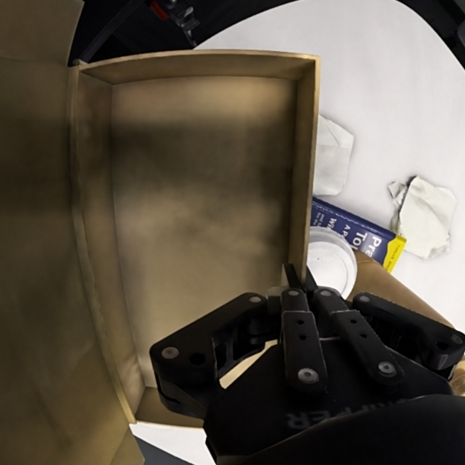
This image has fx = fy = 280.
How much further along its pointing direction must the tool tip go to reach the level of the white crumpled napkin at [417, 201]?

around 22.8 cm

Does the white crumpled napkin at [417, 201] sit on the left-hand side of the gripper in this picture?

no

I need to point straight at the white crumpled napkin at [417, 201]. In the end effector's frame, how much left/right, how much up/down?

24.6 cm right; 1.8 cm up

